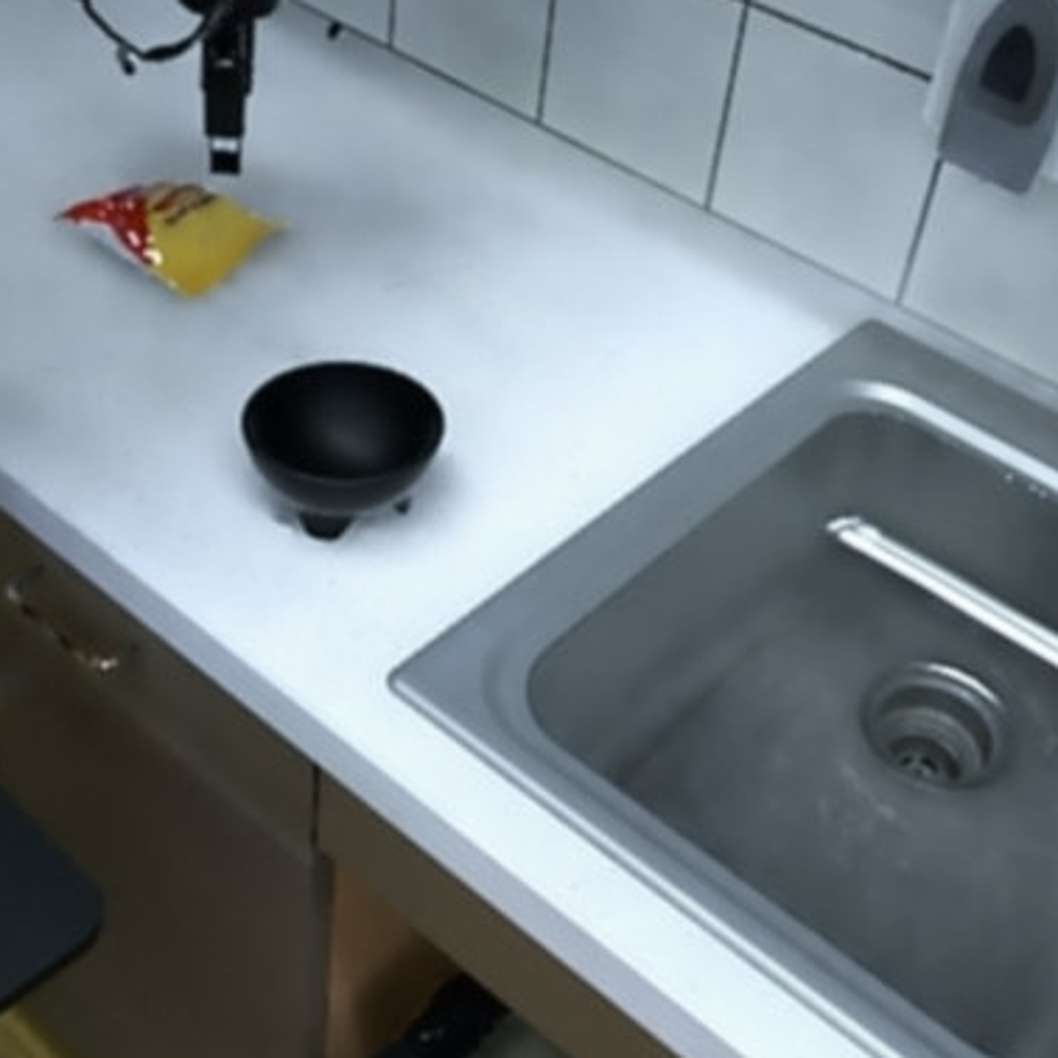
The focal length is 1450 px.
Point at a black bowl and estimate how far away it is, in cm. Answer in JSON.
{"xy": [317, 426], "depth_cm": 94.2}
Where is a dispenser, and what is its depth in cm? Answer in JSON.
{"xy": [1009, 116], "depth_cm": 98.8}
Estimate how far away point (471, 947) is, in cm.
84.6
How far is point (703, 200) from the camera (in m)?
1.315
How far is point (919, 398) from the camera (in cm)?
112.4
